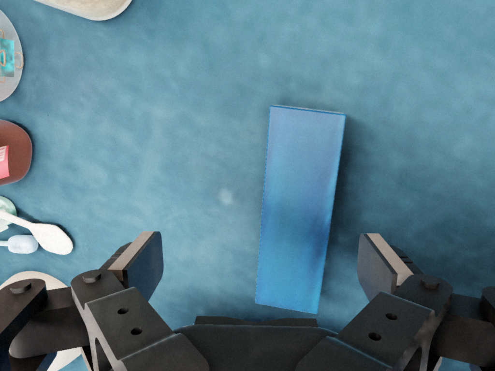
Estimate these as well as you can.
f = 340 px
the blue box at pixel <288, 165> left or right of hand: right
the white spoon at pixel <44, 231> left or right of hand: left
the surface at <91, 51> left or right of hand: left
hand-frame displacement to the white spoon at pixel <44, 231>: 9in to the left, 3in down, 7in forward
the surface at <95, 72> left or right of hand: left
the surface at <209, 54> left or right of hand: left
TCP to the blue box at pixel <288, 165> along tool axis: 4in
